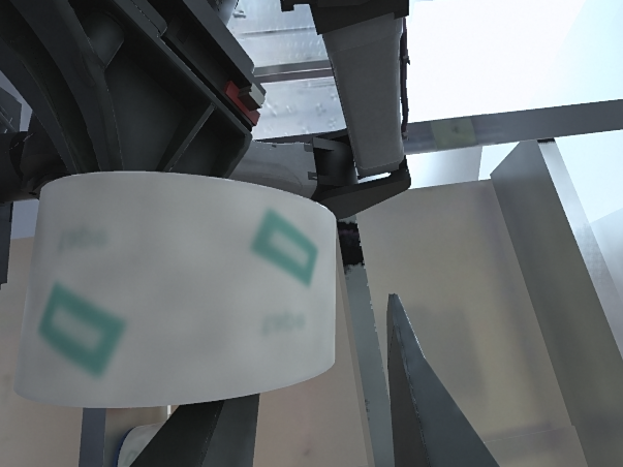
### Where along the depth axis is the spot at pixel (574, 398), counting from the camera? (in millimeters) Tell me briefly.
535 mm from the camera.

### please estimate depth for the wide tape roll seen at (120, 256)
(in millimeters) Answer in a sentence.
I'd estimate 73 mm.

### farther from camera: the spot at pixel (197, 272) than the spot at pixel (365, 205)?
No

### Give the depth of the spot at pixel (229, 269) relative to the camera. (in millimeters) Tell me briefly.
76 mm from the camera.

